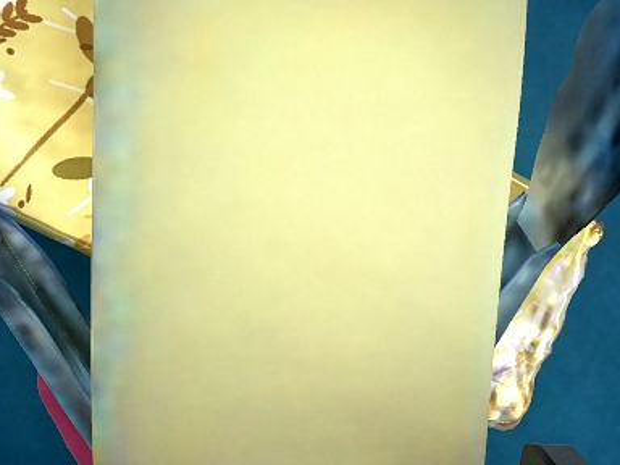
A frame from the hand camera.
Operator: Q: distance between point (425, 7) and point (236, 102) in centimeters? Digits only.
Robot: 3.3
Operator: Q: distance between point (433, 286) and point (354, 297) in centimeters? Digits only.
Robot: 1.3
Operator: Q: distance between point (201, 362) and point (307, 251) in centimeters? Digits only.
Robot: 2.7
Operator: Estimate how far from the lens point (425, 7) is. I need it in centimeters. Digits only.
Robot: 13.9
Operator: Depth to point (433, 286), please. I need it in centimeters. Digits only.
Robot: 14.7
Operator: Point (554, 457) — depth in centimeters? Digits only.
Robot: 13.5
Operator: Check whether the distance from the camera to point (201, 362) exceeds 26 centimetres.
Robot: No
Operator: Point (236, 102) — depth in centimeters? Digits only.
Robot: 14.3
